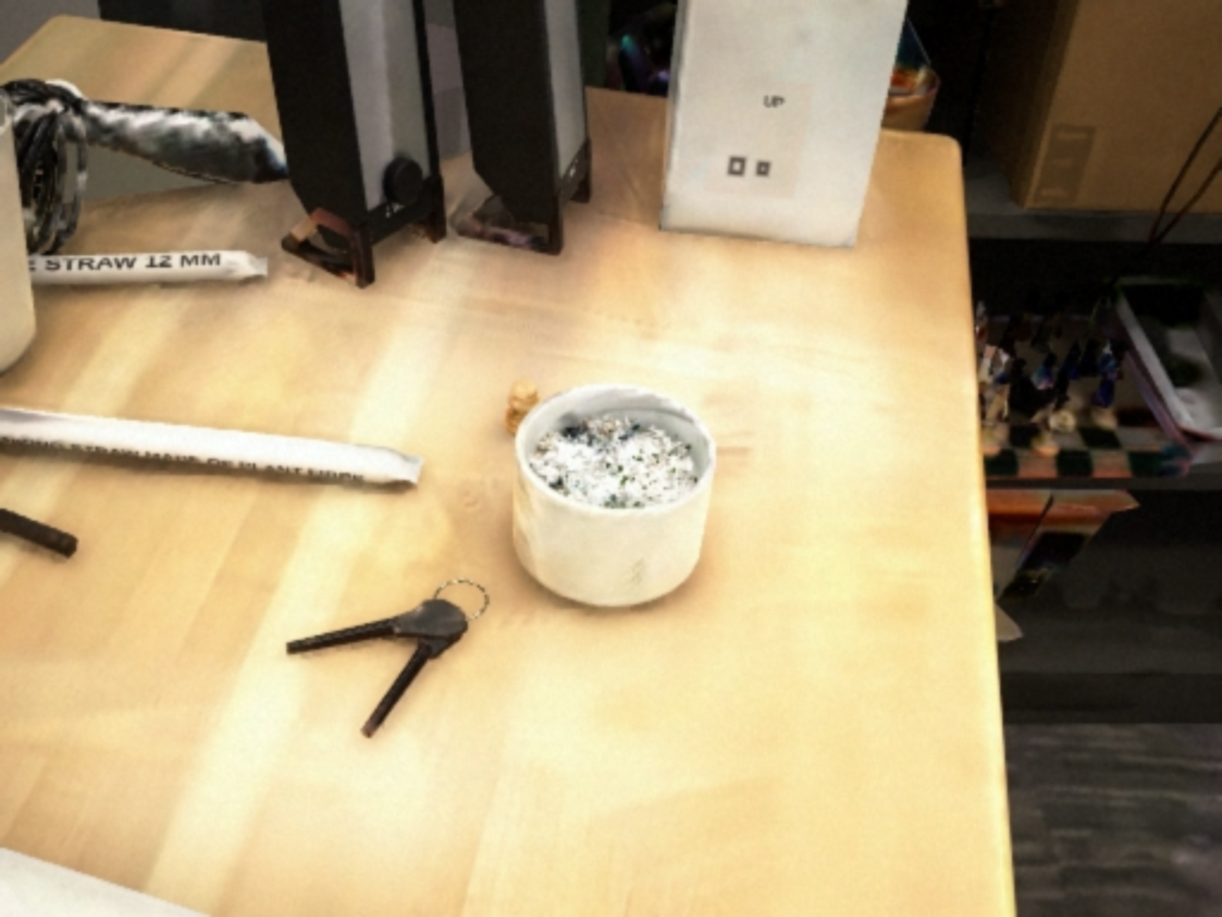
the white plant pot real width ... 0.08 m
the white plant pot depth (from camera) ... 0.58 m
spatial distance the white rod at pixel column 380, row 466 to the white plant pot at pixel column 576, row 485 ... 0.09 m
